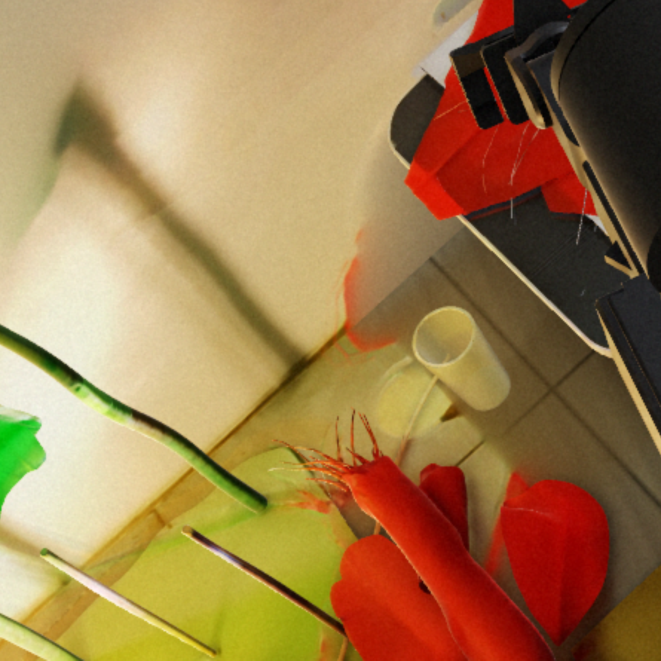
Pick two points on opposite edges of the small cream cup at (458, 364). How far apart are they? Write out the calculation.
Real size ≈ 6.0 cm
Edge pixels: (442, 381), (485, 338)
Size in pixels = sqrt((485 - 442)^2 + (381 - 338)^2) = 61 px
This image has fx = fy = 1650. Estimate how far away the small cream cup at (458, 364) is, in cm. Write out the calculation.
Depth = focal length * real size / size in pixels = 1650 * 6.0 / 61 = 162.3 cm
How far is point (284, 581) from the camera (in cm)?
165.8
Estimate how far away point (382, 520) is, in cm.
156.3
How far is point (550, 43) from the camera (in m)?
1.19
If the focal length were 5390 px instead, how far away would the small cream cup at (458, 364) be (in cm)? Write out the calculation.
Depth = focal length * real size / size in pixels = 5390 * 6.0 / 61 = 530.2 cm
